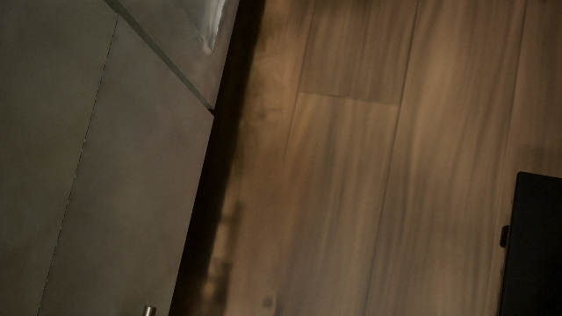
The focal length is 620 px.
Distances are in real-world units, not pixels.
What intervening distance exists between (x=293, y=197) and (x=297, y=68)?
19.5 centimetres

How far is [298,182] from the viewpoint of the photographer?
35.48 inches

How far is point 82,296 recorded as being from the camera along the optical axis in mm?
536

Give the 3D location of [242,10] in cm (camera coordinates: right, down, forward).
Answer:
(-6.0, -23.1, 97.7)

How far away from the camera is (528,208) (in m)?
0.73

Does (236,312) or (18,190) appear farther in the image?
(236,312)

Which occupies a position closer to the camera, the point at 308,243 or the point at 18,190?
the point at 18,190

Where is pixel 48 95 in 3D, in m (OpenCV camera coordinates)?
(-0.162, -0.044, 0.436)

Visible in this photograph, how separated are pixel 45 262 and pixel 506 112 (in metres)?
0.65

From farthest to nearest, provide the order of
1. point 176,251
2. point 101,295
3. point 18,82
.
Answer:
point 176,251
point 101,295
point 18,82

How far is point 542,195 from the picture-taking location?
73.2 cm

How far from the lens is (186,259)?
90.3 cm

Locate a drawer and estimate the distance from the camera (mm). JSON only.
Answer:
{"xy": [165, 158], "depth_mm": 667}

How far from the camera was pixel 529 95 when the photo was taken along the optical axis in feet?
2.87

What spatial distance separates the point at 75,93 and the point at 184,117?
238 millimetres

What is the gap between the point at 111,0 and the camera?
518mm

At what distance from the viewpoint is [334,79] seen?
0.93 m

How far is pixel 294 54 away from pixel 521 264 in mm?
443
